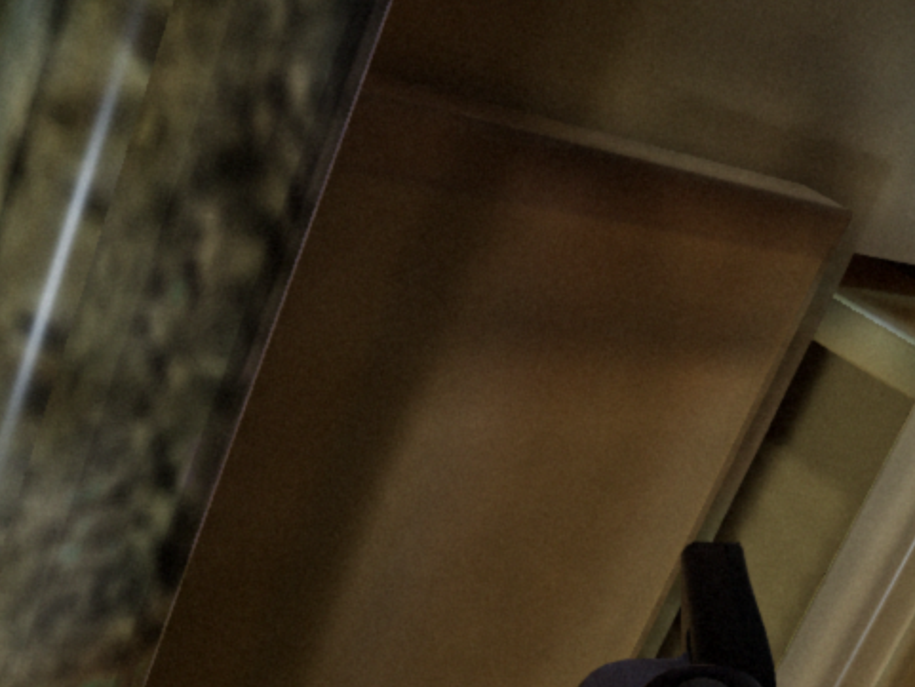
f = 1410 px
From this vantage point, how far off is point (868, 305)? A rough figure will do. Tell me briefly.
Depth: 34 cm.
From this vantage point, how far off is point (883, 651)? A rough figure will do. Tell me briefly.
Depth: 31 cm.
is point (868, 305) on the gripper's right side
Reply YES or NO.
YES
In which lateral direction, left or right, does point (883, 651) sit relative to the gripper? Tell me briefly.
Right, as far as I can tell.
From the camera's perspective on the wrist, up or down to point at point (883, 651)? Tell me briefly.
I'd say down.
